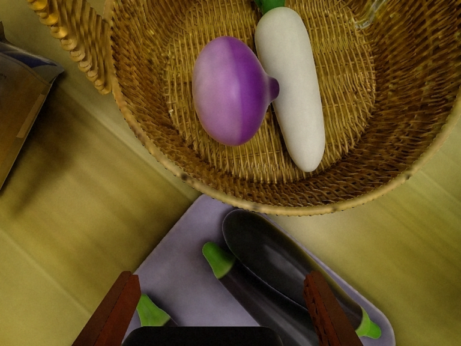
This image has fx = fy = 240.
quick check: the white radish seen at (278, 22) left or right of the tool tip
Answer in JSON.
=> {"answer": "right"}
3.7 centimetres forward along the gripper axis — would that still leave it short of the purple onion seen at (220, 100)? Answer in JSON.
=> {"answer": true}
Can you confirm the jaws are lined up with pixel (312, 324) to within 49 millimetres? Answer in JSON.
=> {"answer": false}
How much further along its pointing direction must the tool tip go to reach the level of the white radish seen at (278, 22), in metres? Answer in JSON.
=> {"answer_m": 0.136}
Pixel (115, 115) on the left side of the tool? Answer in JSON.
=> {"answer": true}
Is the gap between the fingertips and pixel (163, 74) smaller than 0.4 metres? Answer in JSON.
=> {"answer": true}
